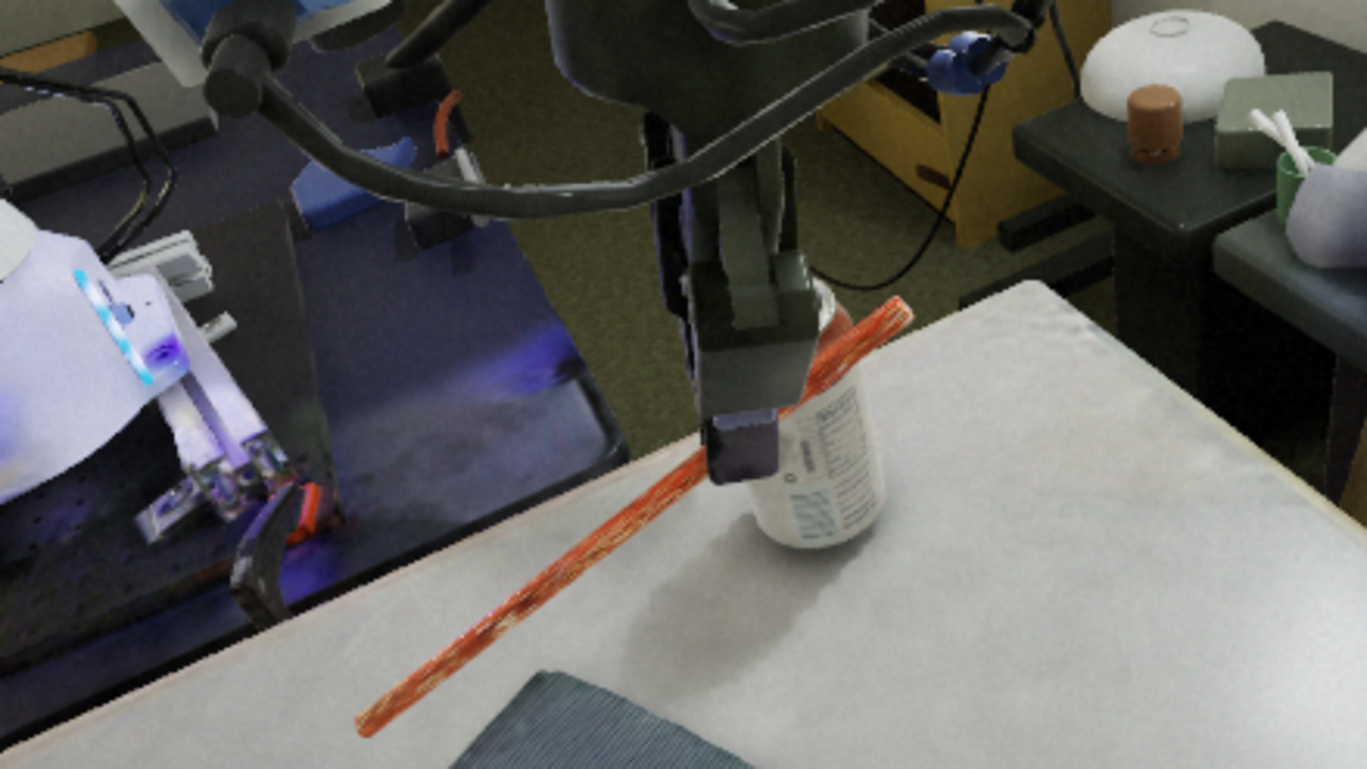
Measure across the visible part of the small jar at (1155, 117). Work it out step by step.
Actual span ≈ 9.1 cm
Edge pixels: (1155, 84), (1155, 164)
Span in pixels = 164 - 84 = 80 px
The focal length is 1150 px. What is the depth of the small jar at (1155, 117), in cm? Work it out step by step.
Depth = focal length × actual span / span in pixels = 1150 × 9.1 / 80 = 130.8 cm
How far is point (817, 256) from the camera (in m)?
2.133
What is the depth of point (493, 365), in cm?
75.8
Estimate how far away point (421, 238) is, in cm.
89.4
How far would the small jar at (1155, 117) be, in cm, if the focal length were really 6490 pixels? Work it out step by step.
Depth = focal length × actual span / span in pixels = 6490 × 9.1 / 80 = 738.2 cm
